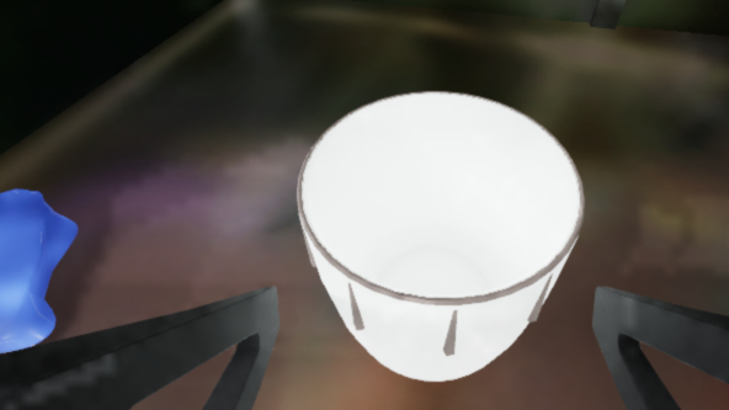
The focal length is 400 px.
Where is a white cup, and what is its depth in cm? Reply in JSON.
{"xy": [462, 193], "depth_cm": 16.6}
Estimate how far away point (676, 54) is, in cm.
32.3
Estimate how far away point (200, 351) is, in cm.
7.9
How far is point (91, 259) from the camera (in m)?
0.184
